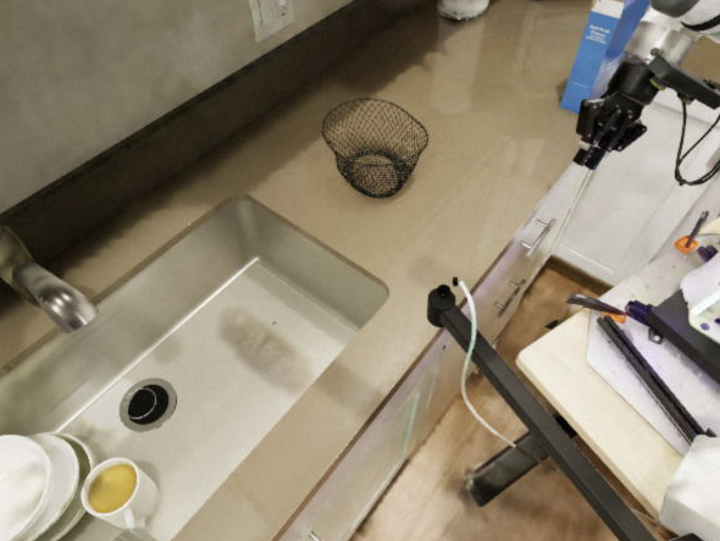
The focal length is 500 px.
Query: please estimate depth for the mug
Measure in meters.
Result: 0.781
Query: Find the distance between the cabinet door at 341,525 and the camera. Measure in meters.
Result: 1.153
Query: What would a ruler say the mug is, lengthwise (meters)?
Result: 0.123
